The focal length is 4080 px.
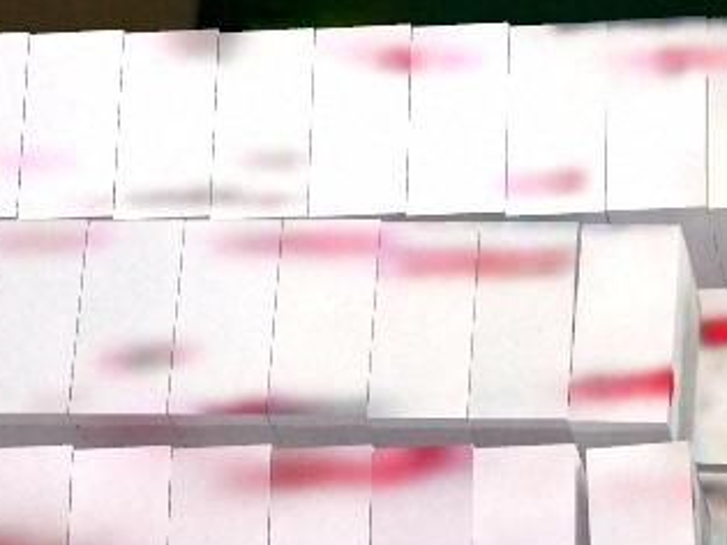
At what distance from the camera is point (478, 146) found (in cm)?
254.6

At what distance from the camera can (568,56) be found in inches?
100.78

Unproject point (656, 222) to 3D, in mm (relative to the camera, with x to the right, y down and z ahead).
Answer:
(182, -31, 2529)

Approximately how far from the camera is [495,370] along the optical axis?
248.4 centimetres

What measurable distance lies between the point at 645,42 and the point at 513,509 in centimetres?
31.7

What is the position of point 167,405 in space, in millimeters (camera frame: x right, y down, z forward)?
(-121, 82, 2516)

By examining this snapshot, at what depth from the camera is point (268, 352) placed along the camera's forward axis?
2.516m

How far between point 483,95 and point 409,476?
25.6 centimetres

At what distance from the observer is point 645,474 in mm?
2441

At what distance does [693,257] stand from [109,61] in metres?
0.394

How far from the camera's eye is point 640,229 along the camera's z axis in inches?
98.62

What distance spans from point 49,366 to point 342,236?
19.9 cm

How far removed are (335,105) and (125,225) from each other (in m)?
0.152

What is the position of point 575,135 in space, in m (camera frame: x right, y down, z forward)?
(0.132, -0.085, 2.538)

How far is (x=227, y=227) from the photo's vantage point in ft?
8.381

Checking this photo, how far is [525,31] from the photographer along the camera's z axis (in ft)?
8.439

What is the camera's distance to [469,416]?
2476mm

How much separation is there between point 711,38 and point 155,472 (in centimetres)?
44.0
